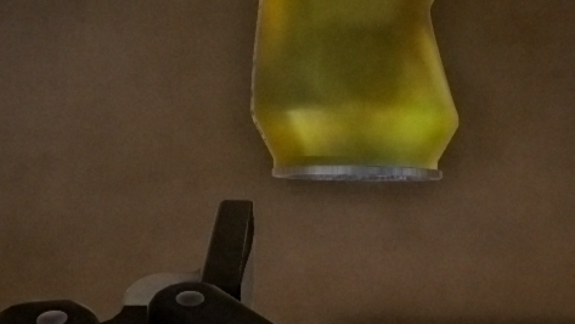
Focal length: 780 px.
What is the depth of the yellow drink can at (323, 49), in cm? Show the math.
Actual span ≈ 5.7 cm
Edges: (254, 46), (439, 56)
Apparent span = √((439 − 254)² + (56 − 46)²) = 185 px
Distance from the camera = focal length × actual span ÷ apparent span = 780 × 5.7 ÷ 185 = 24.0 cm
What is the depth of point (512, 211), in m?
0.287
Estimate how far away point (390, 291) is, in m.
0.285
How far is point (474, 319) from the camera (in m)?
0.288
